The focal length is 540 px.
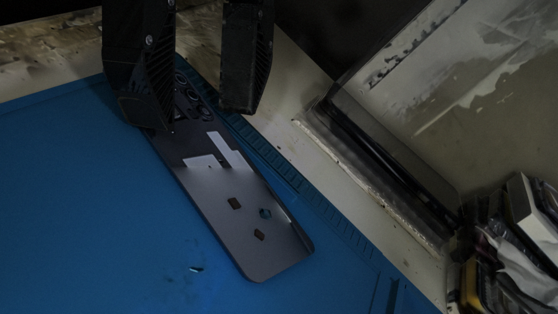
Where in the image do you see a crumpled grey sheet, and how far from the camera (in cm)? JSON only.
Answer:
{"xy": [522, 271], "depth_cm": 39.6}

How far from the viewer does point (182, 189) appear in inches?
11.14

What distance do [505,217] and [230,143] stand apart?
244mm

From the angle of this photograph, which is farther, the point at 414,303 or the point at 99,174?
the point at 414,303

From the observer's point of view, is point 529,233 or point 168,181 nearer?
point 168,181

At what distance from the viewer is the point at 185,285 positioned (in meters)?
0.24

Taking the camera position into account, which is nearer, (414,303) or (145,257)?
(145,257)

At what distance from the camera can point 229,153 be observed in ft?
1.08

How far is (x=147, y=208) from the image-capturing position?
25.6cm

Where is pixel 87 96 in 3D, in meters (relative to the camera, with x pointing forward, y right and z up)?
(0.282, -0.100, 0.032)

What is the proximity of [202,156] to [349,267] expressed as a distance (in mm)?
119

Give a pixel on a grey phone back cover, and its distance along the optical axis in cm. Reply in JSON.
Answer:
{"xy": [198, 150], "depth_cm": 31.0}

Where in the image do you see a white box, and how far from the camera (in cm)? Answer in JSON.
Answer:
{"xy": [522, 213], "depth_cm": 42.8}

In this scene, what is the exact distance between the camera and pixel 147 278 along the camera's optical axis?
0.23 m

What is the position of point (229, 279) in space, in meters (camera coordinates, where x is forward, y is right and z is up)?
(0.261, -0.024, -0.059)

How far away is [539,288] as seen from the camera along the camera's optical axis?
39.5 cm

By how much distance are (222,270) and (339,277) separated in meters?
0.09

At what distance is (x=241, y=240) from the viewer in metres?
0.28

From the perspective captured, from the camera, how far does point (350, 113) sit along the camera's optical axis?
461 mm

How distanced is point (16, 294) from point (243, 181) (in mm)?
157
